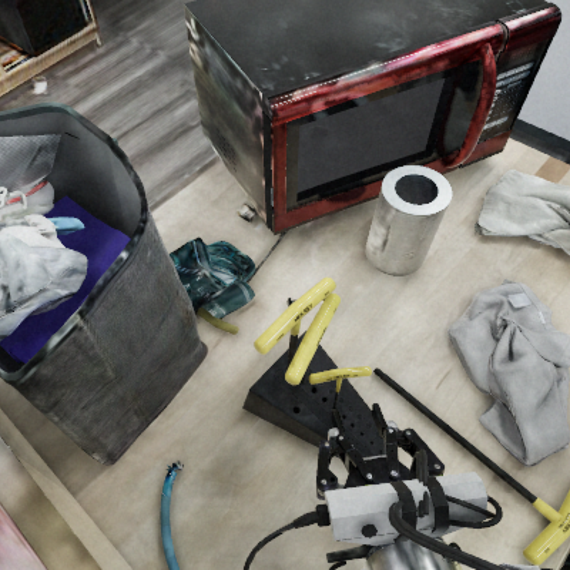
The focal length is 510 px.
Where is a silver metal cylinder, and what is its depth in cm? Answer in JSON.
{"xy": [402, 217], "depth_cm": 73.6}
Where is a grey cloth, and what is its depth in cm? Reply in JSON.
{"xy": [515, 358], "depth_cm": 69.8}
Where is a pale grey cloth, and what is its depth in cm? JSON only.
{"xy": [562, 218], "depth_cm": 85.0}
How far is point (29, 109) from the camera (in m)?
0.672
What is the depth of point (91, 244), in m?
0.707
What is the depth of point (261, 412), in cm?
72.1
